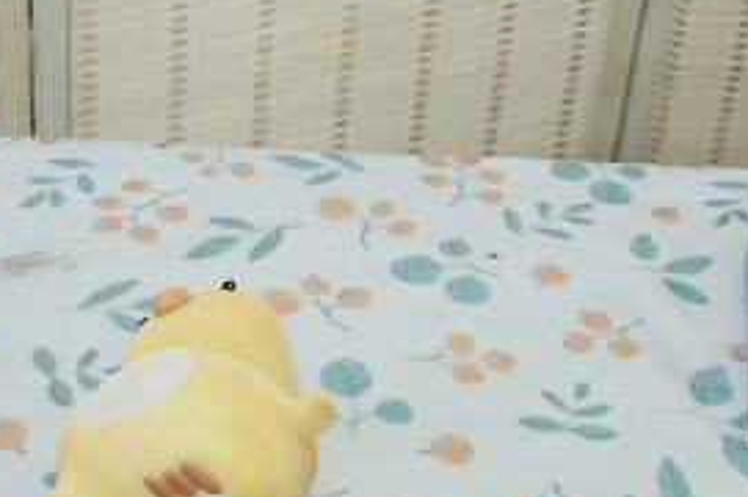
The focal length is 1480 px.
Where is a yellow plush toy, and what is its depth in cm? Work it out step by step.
Position in the image: (189, 440)
Opposite edges: (80, 402), (306, 494)
Span in the image = √((306 − 80)² + (494 − 402)²) = 244 px
Physical span ≈ 11.2 cm
Distance from the camera = focal length × physical span / span in the image = 1480 × 11.2 / 244 = 67.9 cm
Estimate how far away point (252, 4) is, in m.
1.32
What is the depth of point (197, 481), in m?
0.62
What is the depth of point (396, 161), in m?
1.10
